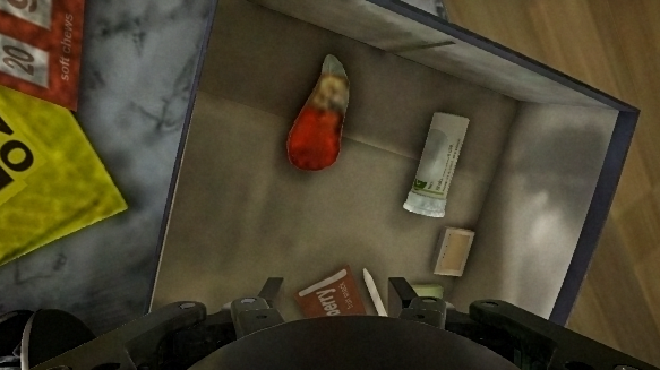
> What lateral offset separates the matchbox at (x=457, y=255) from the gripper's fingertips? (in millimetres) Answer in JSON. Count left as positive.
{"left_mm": -113}
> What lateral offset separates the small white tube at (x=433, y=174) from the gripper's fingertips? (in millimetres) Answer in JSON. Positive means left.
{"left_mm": -78}
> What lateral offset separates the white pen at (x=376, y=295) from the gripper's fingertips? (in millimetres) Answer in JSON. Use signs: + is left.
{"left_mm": -37}
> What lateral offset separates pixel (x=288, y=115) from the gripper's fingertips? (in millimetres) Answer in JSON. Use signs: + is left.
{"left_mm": 34}
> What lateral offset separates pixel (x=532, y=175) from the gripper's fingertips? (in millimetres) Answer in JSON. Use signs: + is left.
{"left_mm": -163}
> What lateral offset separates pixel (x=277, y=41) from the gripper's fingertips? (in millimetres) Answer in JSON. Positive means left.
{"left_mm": 40}
